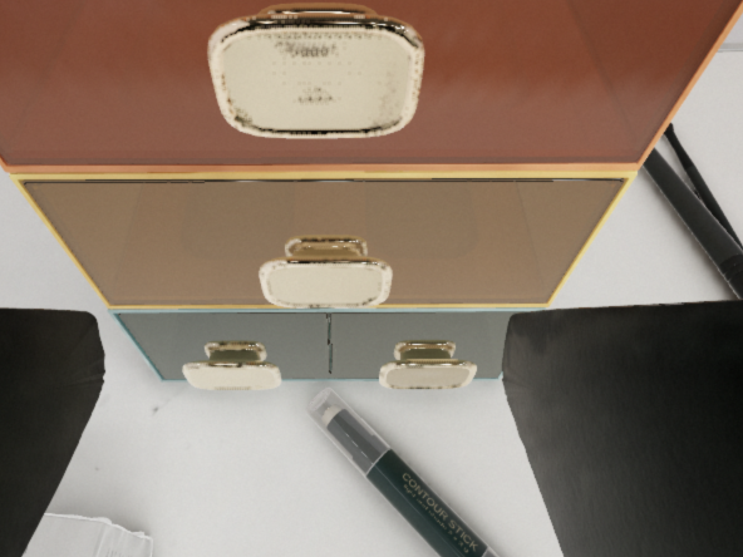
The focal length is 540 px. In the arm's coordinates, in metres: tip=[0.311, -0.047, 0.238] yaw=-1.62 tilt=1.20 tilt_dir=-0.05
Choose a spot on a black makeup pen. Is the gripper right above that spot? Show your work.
Black makeup pen: at (416, 503)
Where the gripper would land: (326, 508)
Offset right in the picture ≈ 0.036 m
Offset up in the picture ≈ -0.001 m
Picture right, in the arm's axes = (cos(yaw), sin(yaw)) = (cos(-1.62), sin(-1.62)) = (-0.049, -0.999)
Picture up, in the arm's axes = (-sin(yaw), cos(yaw)) = (0.999, -0.049)
Move = offset right * picture right + offset up * picture up = 0.036 * (-0.049, -0.999) + (-0.001) * (0.999, -0.049) = (-0.003, -0.036) m
Goal = tip + move = (0.311, -0.047) + (-0.003, -0.036) = (0.308, -0.083) m
Length of the move = sqrt((-0.003)^2 + (-0.036)^2) = 0.036 m
Lined up (within 0.02 m)? 0.036 >= 0.02, so no
